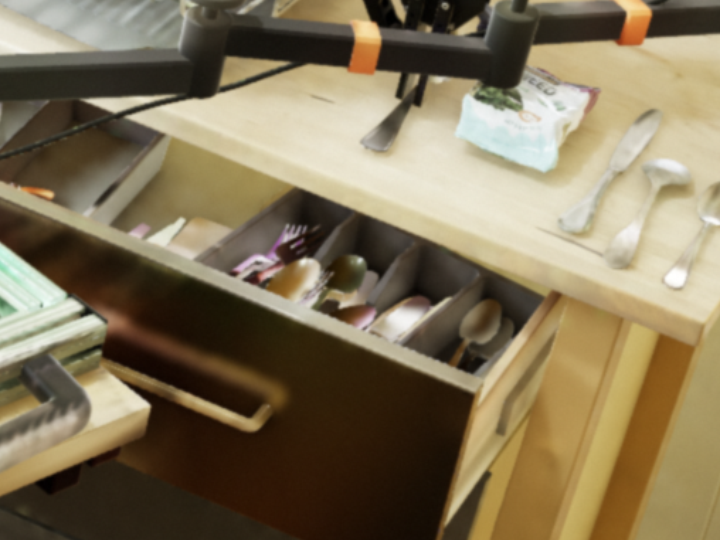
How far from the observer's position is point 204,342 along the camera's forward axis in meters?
2.62

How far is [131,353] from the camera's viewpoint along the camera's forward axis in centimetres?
264.9

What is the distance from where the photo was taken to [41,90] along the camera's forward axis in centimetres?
203.7

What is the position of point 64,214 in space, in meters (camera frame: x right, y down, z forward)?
(-0.230, -0.043, 2.625)

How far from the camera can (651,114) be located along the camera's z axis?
113.23 inches

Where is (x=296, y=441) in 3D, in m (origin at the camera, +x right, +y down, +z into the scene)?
(-0.049, 0.133, 2.624)

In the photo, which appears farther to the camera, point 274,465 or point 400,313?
point 400,313

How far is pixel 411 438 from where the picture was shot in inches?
101.59

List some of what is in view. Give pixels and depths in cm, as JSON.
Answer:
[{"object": "small spoon", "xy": [716, 197], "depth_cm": 276.9}, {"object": "snack packet", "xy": [503, 131], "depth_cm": 274.6}]

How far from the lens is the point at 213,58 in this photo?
207.5 cm

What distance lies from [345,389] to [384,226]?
368 mm

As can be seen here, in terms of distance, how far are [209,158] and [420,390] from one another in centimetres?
55.9

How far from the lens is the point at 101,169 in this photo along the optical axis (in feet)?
9.74

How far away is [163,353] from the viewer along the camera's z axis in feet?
8.65

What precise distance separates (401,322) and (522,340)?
0.18 m

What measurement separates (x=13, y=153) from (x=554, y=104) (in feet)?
2.54

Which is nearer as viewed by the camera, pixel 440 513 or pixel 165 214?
pixel 440 513

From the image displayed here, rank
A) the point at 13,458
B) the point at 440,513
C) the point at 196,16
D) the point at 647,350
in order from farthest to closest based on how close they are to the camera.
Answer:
the point at 647,350 → the point at 440,513 → the point at 13,458 → the point at 196,16
